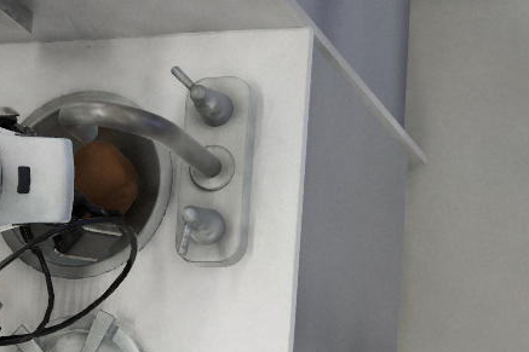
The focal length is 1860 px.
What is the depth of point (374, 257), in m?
1.76
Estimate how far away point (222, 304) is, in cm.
151.0
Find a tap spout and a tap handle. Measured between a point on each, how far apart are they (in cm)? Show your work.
Tap spout: pixel (91, 115), depth ~ 140.2 cm
Tap handle: pixel (211, 105), depth ~ 149.7 cm
Difference in the image plane ~ 9.6 cm
Depth difference = 149.7 - 140.2 = 9.5 cm
Straight-line distance = sqrt(difference in the image plane**2 + depth difference**2) = sqrt(9.6**2 + 9.5**2) = 13.5 cm
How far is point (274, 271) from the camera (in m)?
1.50
